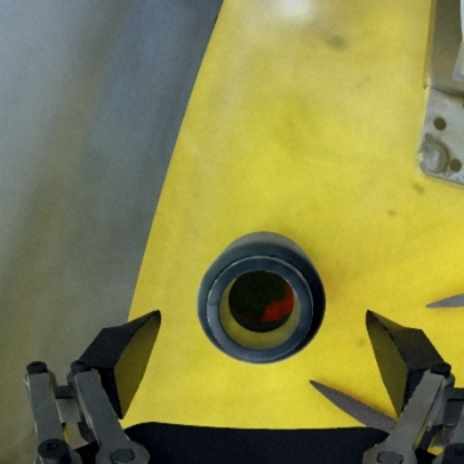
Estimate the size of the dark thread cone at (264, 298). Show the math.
True span ≈ 4.8 cm
Edge pixels: (216, 347), (307, 256)
Span in pixels = √((307 - 216)² + (347 - 256)²) = 129 px
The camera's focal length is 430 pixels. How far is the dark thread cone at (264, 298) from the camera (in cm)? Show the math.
Distance = focal length · true span / span in pixels = 430 · 4.8 / 129 = 16.0 cm
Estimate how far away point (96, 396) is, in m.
0.087
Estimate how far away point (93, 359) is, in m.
0.117
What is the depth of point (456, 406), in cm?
10.3
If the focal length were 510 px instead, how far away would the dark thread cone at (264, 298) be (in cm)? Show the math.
Distance = focal length · true span / span in pixels = 510 · 4.8 / 129 = 19.0 cm
